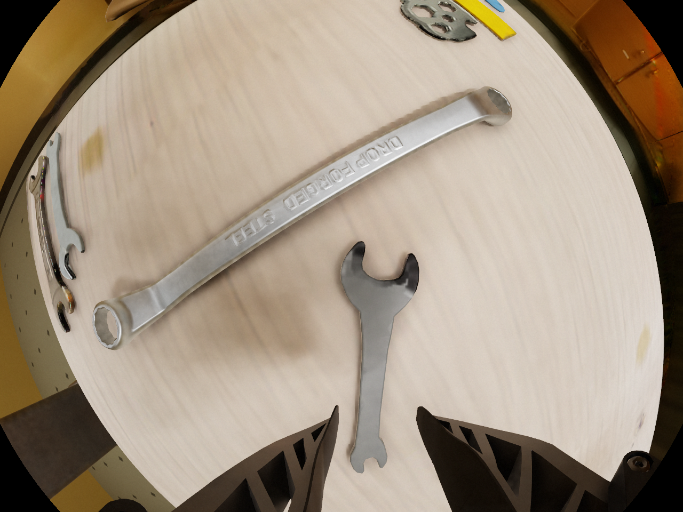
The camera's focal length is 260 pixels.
alignment offset from the gripper axis to the rusty open end wrench near (x=56, y=287) - 21 centimetres to the left, 3 centimetres up
the point at (x=374, y=228) fingertip range - 7 centimetres
jaw alignment to the silver ring wrench near (x=291, y=206) - 3 centimetres to the left, 7 centimetres up
claw tip to the multi hole flat spanner distance - 20 centimetres
the point at (x=559, y=292) left-right relation to gripper - Right
planar TCP move to the point at (x=492, y=282) - 6 centimetres to the right, 4 centimetres up
